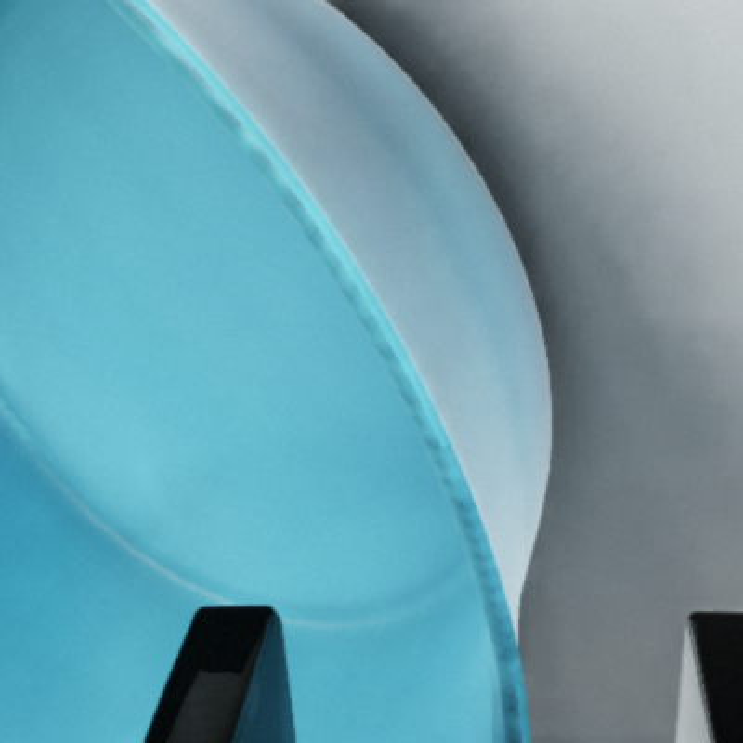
pixel (292, 444) along-axis distance ahead of gripper - 0.083 m
lateral gap from the fingertips to pixel (292, 444) - 0.036 m to the left
gap fingertips pixel (569, 13) - 0.081 m
